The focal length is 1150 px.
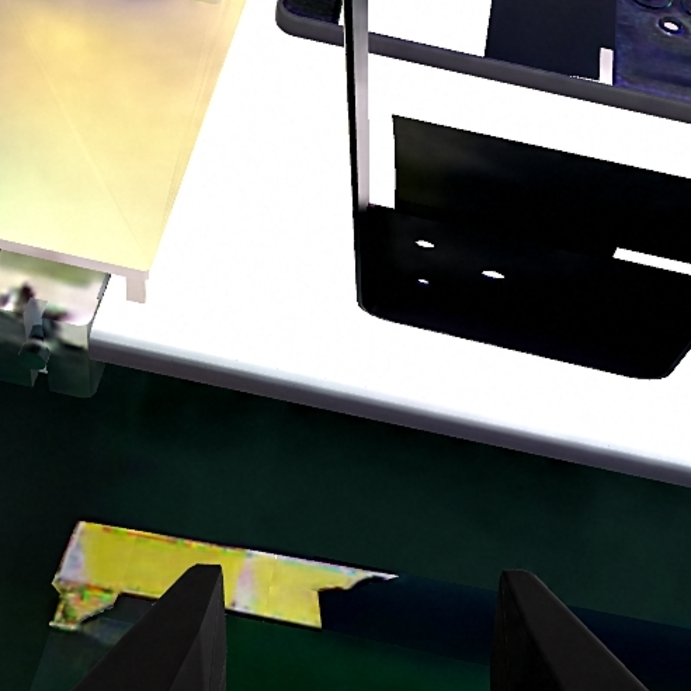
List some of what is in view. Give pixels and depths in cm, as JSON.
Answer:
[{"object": "cream slotted guide plate", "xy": [59, 76], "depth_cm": 34.8}]

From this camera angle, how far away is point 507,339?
0.280 metres

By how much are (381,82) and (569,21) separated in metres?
0.078

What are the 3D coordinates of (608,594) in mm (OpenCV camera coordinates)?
(93, 88, 399)

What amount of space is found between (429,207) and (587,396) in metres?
0.107

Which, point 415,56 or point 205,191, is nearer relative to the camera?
point 205,191

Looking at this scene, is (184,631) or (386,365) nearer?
(184,631)

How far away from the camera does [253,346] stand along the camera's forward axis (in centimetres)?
31.3

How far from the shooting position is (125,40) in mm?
363

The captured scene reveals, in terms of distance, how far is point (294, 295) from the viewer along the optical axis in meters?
0.327

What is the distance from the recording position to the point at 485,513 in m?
0.413

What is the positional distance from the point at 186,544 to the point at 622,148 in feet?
0.652

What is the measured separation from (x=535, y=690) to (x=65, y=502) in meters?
0.321

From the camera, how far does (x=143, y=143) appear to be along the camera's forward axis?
1.099ft

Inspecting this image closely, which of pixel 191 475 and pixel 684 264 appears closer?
pixel 684 264

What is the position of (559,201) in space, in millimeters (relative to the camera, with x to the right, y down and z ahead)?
(40, -27, 216)

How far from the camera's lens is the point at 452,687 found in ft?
1.209

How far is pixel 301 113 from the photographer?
37.6cm
